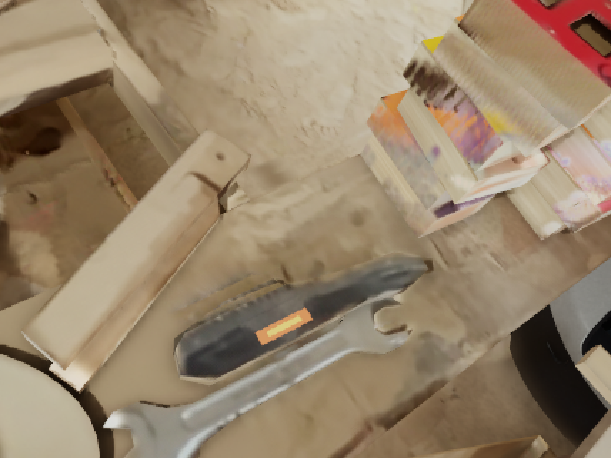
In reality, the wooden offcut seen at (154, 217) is 5 centimetres wide.
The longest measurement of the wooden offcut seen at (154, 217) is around 25 centimetres.
